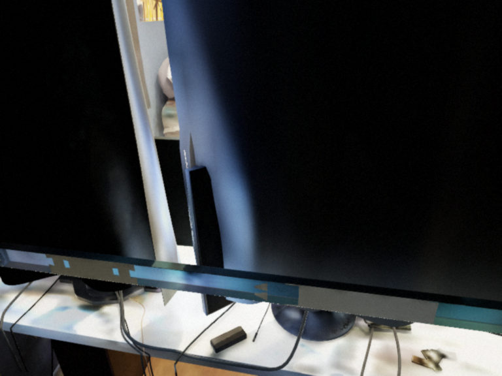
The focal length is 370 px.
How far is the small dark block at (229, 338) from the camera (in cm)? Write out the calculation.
True size ≈ 8.0 cm
Edges: (212, 347), (244, 331)
Size in pixels = √((244 − 212)² + (347 − 331)²) = 36 px
Depth = focal length × true size ÷ size in pixels = 370 × 8.0 ÷ 36 = 82.2 cm
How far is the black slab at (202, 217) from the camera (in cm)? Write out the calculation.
True size ≈ 4.7 cm
Edges: (191, 219), (216, 215)
Size in pixels = √((216 − 191)² + (219 − 215)²) = 25 px
Depth = focal length × true size ÷ size in pixels = 370 × 4.7 ÷ 25 = 69.6 cm
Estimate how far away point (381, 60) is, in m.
0.51
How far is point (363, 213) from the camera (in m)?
0.62
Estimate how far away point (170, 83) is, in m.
2.62
